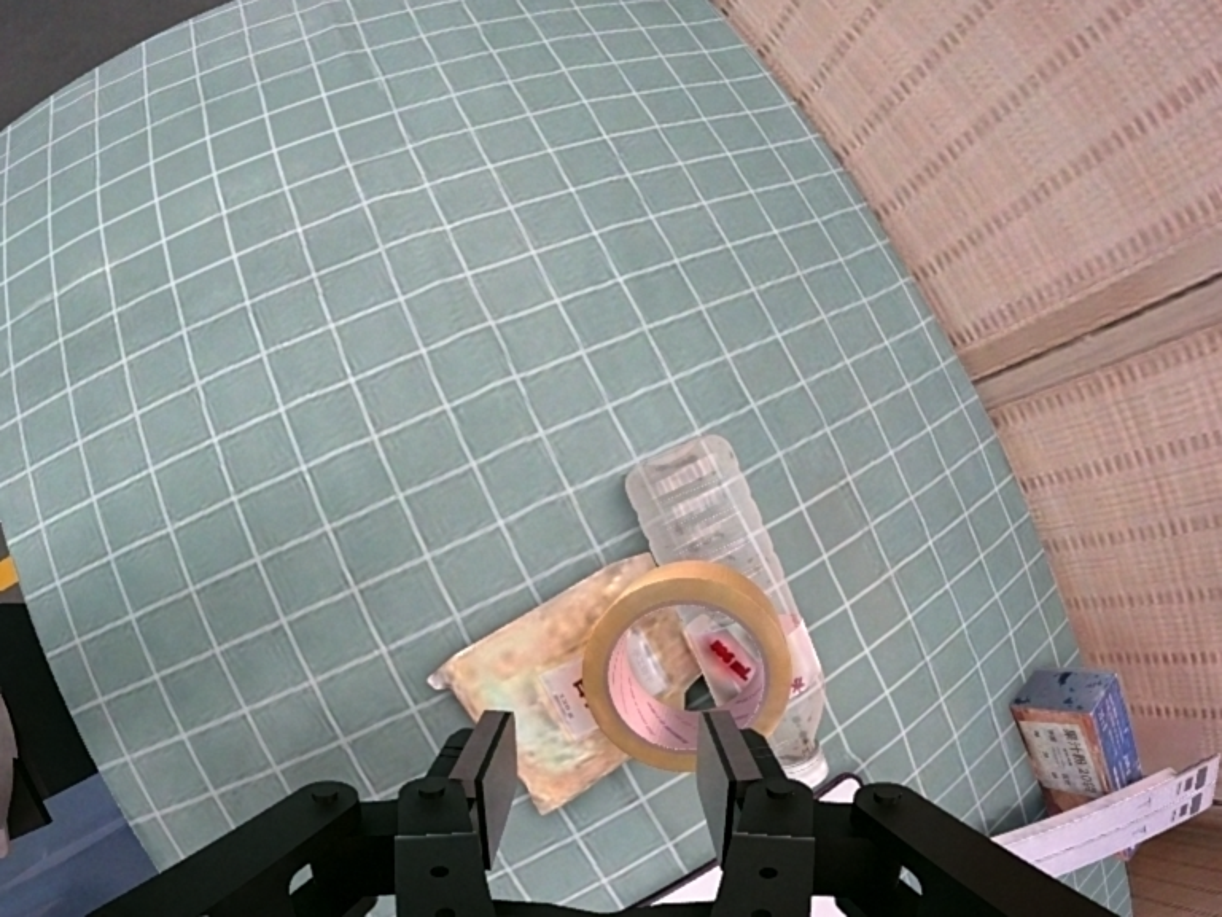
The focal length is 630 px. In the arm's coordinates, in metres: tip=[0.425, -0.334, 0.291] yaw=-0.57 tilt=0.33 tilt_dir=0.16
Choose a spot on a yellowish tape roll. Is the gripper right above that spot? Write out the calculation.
Yellowish tape roll: pixel (677, 729)
Spot straight below the gripper: (519, 658)
Gap right in the image ≈ 0.075 m
Gap up in the image ≈ -0.034 m
Image right, in the arm's axes = (cos(yaw), sin(yaw)) = (cos(-0.57), sin(-0.57)) = (0.842, -0.540)
Image up, in the arm's axes = (-sin(yaw), cos(yaw)) = (0.540, 0.842)
Move = gap right · image right + gap up · image up = 0.075 · (0.842, -0.540) + (-0.034) · (0.540, 0.842) = (0.045, -0.069) m
Goal = tip + move = (0.425, -0.334) + (0.045, -0.069) = (0.470, -0.403) m
Length of the move = √(0.045² + (-0.069)²) = 0.082 m
Lined up (within 0.02 m)? 0.082 ≥ 0.02, so no
